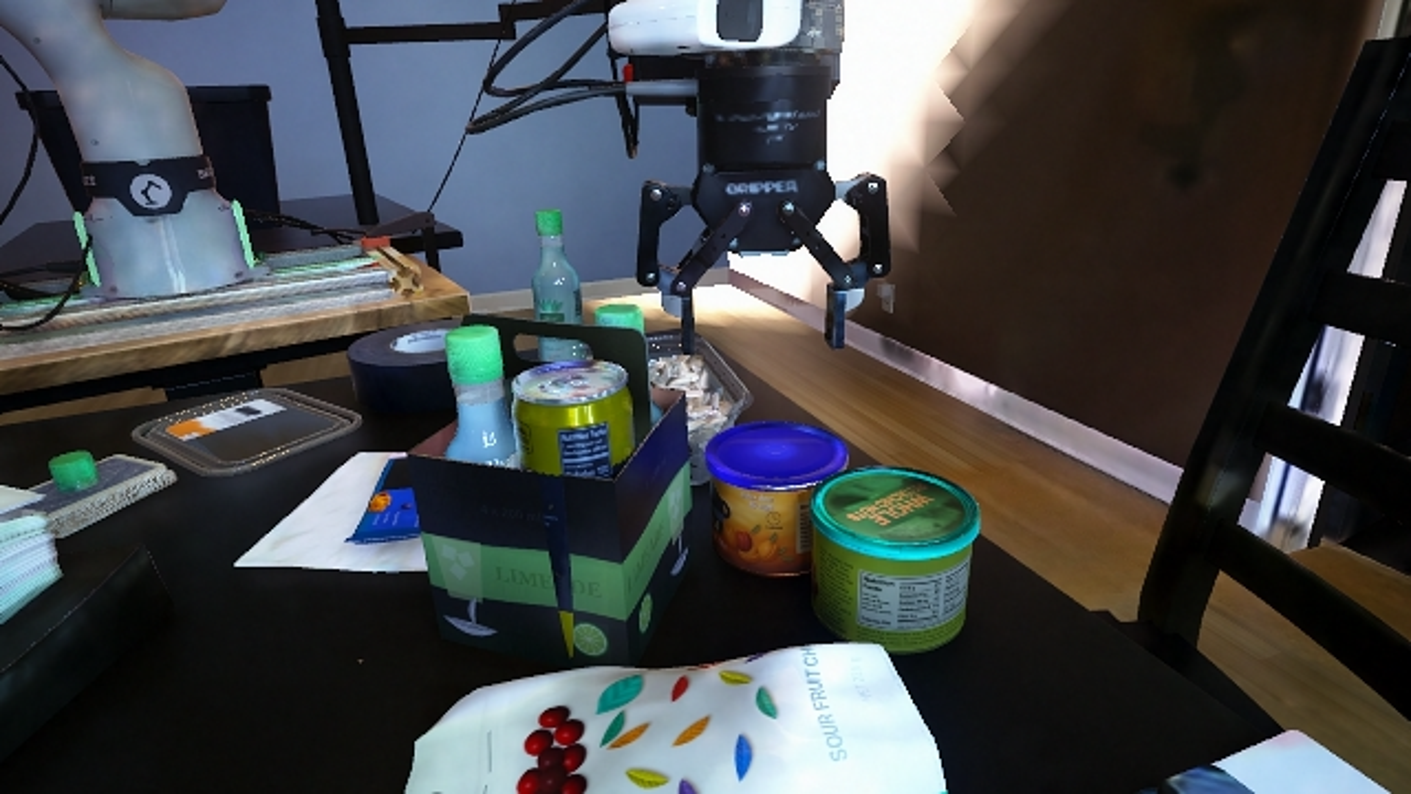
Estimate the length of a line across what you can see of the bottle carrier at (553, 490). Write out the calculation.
Actual span ≈ 15.2 cm
Edges: (412, 490), (690, 490)
Span in the image = 690 − 412 = 278 px
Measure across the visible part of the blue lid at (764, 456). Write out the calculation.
Actual span ≈ 8.8 cm
Edges: (703, 456), (848, 456)
Span in the image = 848 − 703 = 145 px
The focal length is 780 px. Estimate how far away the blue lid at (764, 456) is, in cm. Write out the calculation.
Distance = focal length × actual span / span in the image = 780 × 8.8 / 145 = 47.3 cm
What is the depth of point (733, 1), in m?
0.354
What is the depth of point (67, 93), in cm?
78.1
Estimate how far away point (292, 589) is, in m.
0.468
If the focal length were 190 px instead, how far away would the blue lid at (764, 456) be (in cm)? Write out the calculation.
Distance = focal length × actual span / span in the image = 190 × 8.8 / 145 = 11.5 cm
